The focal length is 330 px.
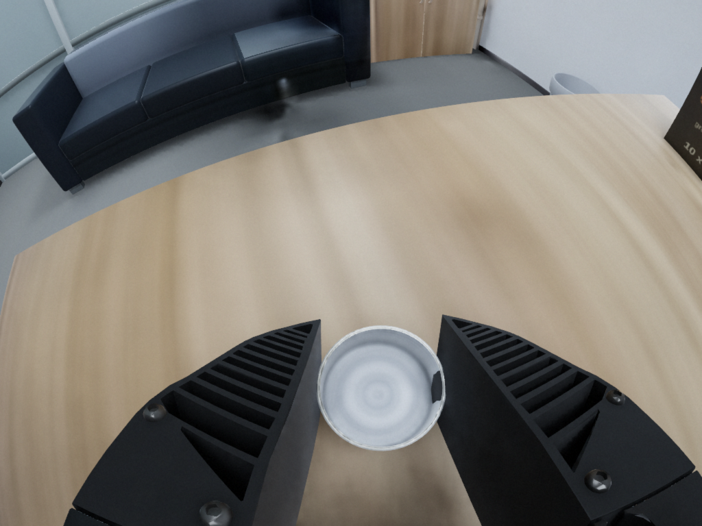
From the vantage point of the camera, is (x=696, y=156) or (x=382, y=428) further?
(x=696, y=156)

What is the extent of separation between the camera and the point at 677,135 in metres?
0.197

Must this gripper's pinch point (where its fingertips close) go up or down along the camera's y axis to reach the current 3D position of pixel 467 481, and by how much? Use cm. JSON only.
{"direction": "down", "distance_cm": 1.8}

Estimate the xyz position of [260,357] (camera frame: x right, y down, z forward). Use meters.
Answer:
(-0.017, 0.018, 0.061)

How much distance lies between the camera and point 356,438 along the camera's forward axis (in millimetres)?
80

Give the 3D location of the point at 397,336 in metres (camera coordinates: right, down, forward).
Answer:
(0.013, 0.020, 0.088)

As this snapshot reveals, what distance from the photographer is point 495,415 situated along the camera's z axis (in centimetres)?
4.9

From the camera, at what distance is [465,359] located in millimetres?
63

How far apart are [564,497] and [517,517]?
0.014 metres

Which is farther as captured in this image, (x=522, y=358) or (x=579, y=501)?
(x=522, y=358)

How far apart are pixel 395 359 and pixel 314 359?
3.1cm

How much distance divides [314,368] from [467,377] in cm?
3.3

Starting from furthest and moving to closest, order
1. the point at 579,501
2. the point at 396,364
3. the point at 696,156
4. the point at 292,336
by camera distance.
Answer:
1. the point at 696,156
2. the point at 396,364
3. the point at 292,336
4. the point at 579,501

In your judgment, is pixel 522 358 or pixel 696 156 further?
pixel 696 156

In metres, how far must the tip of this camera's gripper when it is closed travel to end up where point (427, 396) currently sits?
0.017

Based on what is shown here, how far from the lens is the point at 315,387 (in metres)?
0.072

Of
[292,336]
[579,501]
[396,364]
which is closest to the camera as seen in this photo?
[579,501]

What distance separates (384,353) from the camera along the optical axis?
0.093 m

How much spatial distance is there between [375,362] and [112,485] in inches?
2.91

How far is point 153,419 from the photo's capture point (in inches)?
1.55

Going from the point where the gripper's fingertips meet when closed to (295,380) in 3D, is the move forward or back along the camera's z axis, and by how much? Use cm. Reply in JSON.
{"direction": "back", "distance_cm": 3.0}

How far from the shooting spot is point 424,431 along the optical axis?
0.225 ft

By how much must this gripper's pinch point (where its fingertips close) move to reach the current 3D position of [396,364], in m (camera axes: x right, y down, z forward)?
(0.006, 0.002, 0.007)

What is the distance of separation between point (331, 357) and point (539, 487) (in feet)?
0.199

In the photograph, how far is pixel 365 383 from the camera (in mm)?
88

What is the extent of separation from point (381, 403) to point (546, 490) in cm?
5.7

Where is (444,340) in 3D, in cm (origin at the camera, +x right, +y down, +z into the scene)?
(2.3, 1.9, 7.7)
